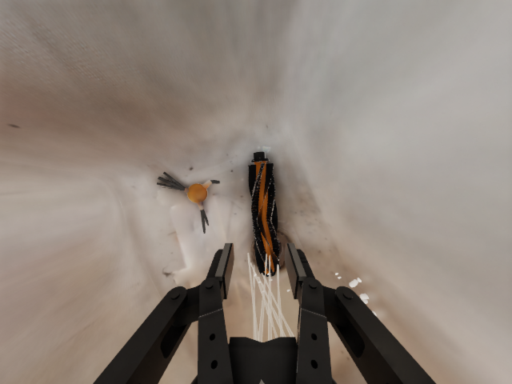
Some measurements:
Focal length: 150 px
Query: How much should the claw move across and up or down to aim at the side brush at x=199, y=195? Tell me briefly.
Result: Approximately 0.084m to the left and 0.020m up.
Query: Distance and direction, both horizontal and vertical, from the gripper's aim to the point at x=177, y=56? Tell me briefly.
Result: Shift it 0.052m to the left and 0.146m up.
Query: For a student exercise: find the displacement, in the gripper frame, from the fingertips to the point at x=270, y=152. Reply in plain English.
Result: 0.018m to the right, 0.078m up and 0.114m forward to reach the point at x=270, y=152.
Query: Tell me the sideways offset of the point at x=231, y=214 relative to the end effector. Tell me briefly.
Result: 0.041m to the left, roughly.
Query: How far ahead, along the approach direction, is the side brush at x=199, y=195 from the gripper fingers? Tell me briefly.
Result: Roughly 0.093m.
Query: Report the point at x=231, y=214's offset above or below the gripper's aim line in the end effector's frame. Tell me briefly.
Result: Move 0.013m down.
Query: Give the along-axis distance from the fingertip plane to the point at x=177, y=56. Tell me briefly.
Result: 0.008m more.
